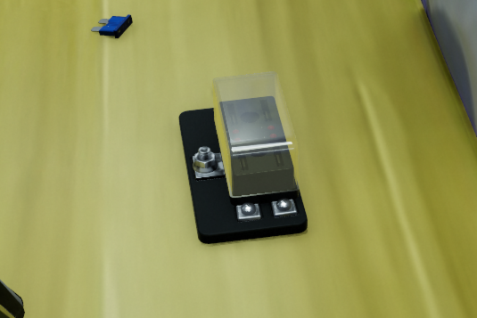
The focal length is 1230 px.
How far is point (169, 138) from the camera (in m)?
0.628
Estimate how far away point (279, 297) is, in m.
0.530
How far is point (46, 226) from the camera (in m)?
0.579
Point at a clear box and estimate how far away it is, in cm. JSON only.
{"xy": [271, 146], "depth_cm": 55.5}
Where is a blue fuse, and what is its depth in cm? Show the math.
Pixel: (115, 22)
Edges: (91, 30), (130, 25)
Span in pixels = √((130 − 91)² + (30 − 25)²) = 39 px
Physical span ≈ 2.3 cm
Depth = focal length × physical span / span in pixels = 1230 × 2.3 / 39 = 72.5 cm
